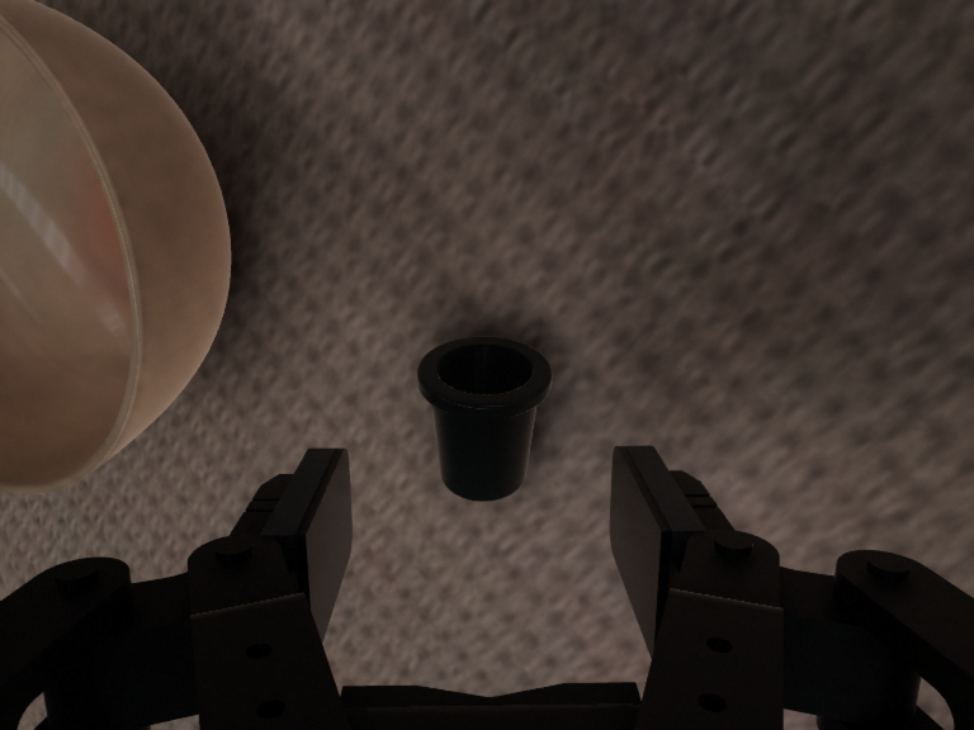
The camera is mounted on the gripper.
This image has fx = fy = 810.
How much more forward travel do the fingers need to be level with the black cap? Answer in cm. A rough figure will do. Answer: 2
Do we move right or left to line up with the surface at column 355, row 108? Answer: left
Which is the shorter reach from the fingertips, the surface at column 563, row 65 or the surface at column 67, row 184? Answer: surface at column 563, row 65
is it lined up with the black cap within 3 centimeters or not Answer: Yes
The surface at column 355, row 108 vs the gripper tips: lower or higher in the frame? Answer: Higher
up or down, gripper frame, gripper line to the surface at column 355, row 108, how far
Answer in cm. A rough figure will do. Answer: up: 7
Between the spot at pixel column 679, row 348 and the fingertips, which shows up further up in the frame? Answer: The spot at pixel column 679, row 348
